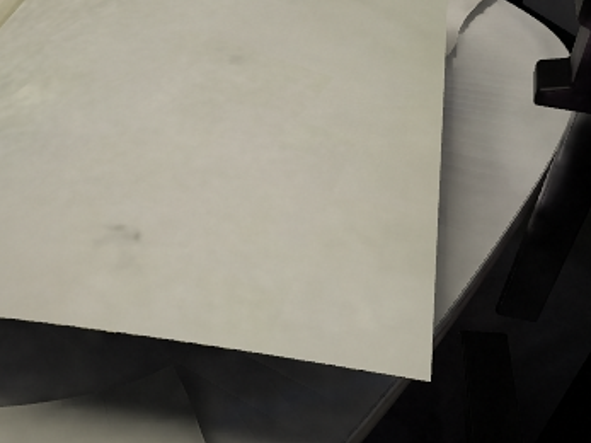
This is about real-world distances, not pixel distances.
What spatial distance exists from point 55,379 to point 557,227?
7.74 inches

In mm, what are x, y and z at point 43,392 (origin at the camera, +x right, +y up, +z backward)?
(-80, -54, -216)

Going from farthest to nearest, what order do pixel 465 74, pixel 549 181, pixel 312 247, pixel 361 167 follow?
pixel 465 74 → pixel 549 181 → pixel 361 167 → pixel 312 247

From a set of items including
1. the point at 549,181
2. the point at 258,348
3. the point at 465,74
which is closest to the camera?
the point at 258,348

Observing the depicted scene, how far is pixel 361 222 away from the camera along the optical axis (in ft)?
0.659

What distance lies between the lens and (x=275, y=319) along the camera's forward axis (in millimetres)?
174

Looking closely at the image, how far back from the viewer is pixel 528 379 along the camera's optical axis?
1.058m

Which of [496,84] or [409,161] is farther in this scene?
[496,84]

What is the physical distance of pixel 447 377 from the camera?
3.468ft

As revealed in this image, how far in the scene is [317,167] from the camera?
0.218 metres

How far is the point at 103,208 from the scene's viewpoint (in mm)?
203

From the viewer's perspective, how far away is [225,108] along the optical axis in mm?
239

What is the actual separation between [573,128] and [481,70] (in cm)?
10.9

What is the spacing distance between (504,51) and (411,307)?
0.737ft

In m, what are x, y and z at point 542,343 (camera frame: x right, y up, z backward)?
(0.392, -0.194, -1.106)

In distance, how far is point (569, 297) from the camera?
3.849 feet

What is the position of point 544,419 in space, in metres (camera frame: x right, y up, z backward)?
(0.362, -0.289, -1.010)

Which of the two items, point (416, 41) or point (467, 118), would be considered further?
point (467, 118)

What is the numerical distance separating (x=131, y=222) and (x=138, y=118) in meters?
0.051

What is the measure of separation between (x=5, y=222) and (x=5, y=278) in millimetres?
23

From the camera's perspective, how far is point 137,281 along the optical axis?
0.597 ft

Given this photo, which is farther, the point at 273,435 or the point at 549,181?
the point at 549,181

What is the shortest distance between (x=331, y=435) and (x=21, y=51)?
188 millimetres
